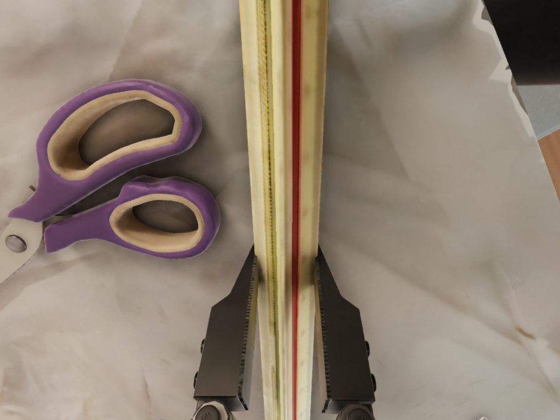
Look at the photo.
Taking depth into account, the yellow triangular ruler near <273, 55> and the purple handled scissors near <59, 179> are 104 millimeters apart.
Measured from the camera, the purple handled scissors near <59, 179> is 121 millimeters away.
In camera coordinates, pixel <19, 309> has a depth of 168 millimeters.
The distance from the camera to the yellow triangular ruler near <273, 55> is 74 millimeters.
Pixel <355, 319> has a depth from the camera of 94 millimeters.
